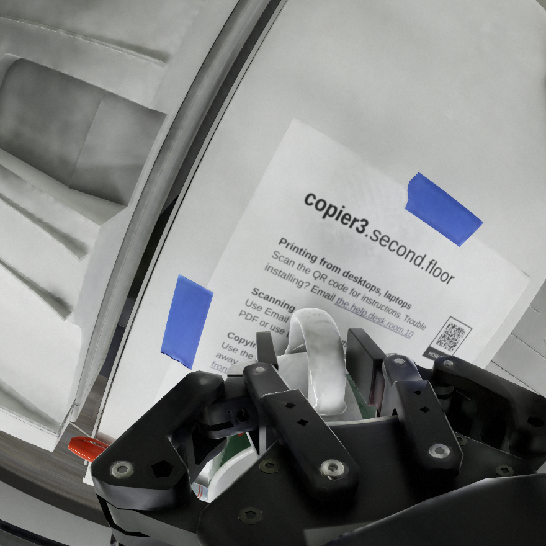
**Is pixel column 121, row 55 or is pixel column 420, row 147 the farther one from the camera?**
pixel column 420, row 147

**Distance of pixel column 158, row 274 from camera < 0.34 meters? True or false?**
true

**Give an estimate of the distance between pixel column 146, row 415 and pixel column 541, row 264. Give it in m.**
around 0.290 meters

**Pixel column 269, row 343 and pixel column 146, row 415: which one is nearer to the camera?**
pixel column 146, row 415

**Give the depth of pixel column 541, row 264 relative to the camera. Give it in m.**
around 0.235 meters

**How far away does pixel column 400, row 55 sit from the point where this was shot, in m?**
around 0.175 meters

